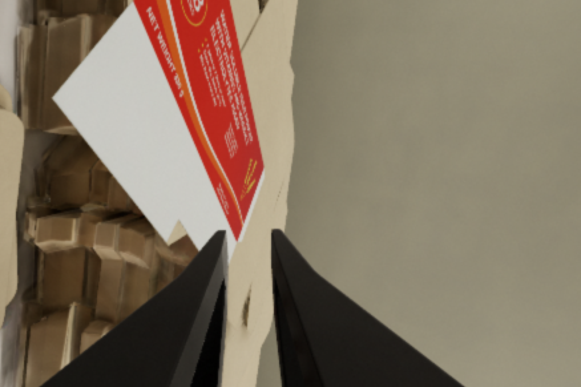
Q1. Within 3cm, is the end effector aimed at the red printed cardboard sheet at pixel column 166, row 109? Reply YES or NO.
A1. NO

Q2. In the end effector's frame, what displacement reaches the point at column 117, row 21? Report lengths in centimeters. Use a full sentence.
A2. The end effector reaches the point at column 117, row 21 with its fingertips after moving 5.1cm left, 5.9cm up and 6.8cm forward.

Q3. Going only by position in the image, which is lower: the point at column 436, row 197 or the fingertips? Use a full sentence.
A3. The fingertips are lower in the image.

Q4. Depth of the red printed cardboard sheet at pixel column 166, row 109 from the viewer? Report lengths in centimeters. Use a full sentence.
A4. Judging by eye, the red printed cardboard sheet at pixel column 166, row 109 is 18.5cm from the camera.

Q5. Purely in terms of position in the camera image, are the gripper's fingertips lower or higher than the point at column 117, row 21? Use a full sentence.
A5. The gripper's fingertips are lower in the camera image.

